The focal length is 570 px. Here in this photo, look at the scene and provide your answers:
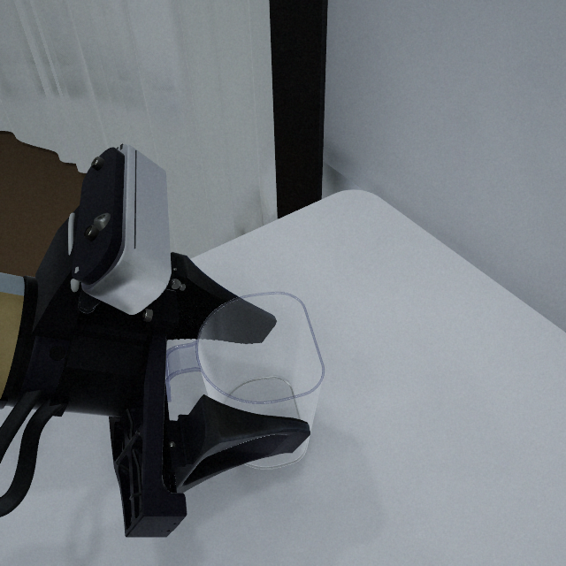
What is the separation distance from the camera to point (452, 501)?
0.34 meters

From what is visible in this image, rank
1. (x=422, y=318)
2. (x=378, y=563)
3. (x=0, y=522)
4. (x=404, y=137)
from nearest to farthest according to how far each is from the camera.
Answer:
(x=378, y=563) → (x=0, y=522) → (x=422, y=318) → (x=404, y=137)

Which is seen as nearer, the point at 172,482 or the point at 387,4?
the point at 172,482

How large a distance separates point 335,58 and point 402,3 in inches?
3.95

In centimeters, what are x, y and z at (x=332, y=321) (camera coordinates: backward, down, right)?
(-43.7, 2.9, 3.7)

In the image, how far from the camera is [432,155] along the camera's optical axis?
0.47 meters

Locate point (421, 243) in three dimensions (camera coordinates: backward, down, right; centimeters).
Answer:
(-49.7, -3.4, 12.0)

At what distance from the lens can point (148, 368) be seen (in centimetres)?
24.7

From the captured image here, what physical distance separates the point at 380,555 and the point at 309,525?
4.2 centimetres

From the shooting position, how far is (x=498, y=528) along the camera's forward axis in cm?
32.5

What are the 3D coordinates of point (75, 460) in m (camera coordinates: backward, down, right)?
(-0.360, 0.111, -0.130)

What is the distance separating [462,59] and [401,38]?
60 millimetres

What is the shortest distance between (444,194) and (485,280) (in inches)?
3.09

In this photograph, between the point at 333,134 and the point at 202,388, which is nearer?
the point at 202,388

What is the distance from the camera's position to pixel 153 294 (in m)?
0.20

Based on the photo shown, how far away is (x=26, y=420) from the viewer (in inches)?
15.02

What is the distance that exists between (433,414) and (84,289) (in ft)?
0.85

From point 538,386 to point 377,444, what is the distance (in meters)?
0.12

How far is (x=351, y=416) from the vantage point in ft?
1.24

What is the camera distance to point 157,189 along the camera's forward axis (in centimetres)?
23.4

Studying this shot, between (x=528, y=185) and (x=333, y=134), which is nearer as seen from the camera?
(x=528, y=185)

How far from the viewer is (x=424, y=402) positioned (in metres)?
0.38

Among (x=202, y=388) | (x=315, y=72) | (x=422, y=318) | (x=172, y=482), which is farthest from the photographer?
(x=315, y=72)
